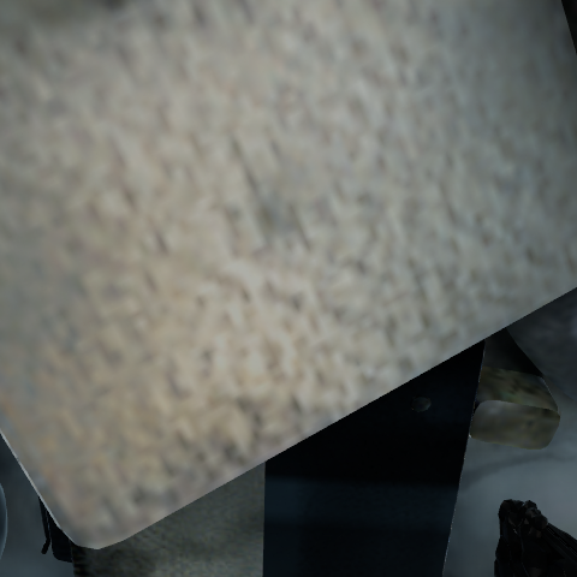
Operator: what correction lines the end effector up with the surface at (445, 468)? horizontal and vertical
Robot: Aligning the claw with the surface at (445, 468) in the tool frame takes 1.2 inches right and 0.3 inches up.
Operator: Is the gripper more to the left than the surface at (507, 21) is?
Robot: Yes.
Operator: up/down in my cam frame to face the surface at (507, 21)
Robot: For the fingers to point right at the surface at (507, 21), the wrist-cam view says move up.
